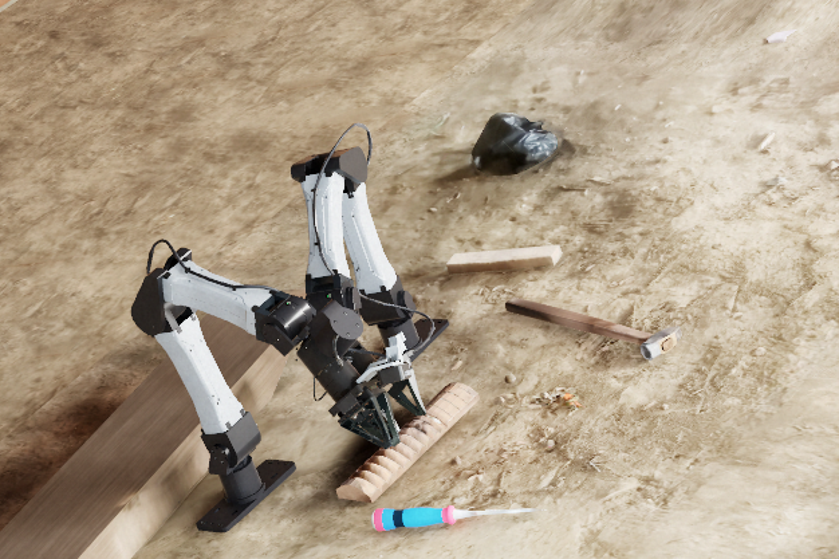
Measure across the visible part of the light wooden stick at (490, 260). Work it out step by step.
Physical span ≈ 22.0 cm
Endpoints: (446, 264), (561, 254)
Apparent span = √((561 - 446)² + (264 - 254)²) = 115 px
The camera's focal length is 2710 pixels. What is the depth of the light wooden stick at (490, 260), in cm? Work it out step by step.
Depth = focal length · physical span / apparent span = 2710 · 22.0 / 115 = 518.4 cm
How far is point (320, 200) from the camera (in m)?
4.532
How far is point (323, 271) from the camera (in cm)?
450.1
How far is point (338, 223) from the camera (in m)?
4.541
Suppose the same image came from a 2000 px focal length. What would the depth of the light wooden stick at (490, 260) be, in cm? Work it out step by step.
Depth = focal length · physical span / apparent span = 2000 · 22.0 / 115 = 382.6 cm
